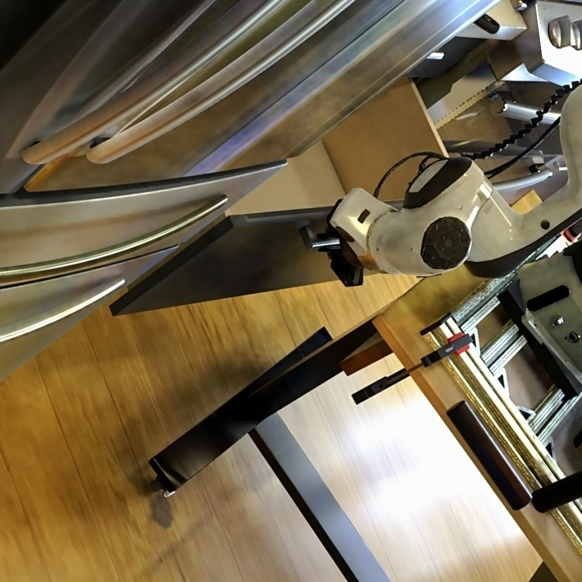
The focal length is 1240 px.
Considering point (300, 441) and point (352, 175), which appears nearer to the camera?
point (352, 175)

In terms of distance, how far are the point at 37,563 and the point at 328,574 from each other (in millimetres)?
679

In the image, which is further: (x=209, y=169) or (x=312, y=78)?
(x=209, y=169)

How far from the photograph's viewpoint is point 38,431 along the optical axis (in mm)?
2222

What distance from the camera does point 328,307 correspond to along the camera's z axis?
9.561ft

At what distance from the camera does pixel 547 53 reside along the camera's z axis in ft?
7.071

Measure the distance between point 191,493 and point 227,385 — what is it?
0.909 ft

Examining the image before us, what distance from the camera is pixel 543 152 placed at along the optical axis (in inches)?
112.41

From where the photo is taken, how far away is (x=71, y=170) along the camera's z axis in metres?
1.263

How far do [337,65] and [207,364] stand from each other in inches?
52.64

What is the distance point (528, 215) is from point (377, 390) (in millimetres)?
360

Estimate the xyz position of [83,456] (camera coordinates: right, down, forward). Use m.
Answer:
(-0.378, 0.302, 2.263)

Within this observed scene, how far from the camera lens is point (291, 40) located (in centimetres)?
104.0

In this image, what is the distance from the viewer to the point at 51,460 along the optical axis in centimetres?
221.3

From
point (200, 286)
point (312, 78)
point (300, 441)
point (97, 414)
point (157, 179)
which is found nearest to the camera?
point (312, 78)

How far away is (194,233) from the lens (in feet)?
5.698

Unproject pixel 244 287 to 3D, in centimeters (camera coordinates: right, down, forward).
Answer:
(-7.9, -0.5, 209.5)
